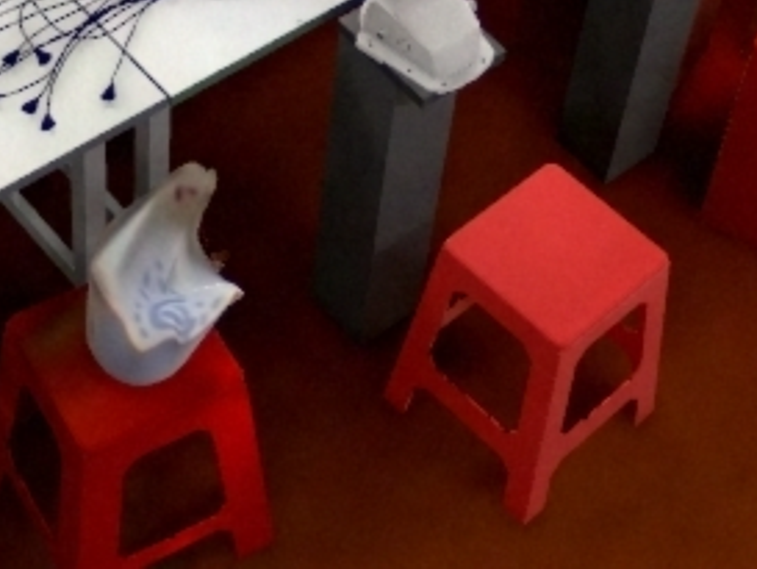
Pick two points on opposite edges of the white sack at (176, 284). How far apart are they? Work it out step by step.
True span ≈ 21.8 cm
Edges: (105, 224), (217, 319)
Span in pixels = √((217 − 105)² + (319 − 224)²) = 147 px
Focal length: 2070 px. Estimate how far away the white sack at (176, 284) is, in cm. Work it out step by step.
Depth = focal length × true span ÷ span in pixels = 2070 × 21.8 ÷ 147 = 307.0 cm
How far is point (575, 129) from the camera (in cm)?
400.2
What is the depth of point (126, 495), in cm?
343.9
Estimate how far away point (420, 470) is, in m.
3.534
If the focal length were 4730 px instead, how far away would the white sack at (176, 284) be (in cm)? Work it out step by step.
Depth = focal length × true span ÷ span in pixels = 4730 × 21.8 ÷ 147 = 701.5 cm
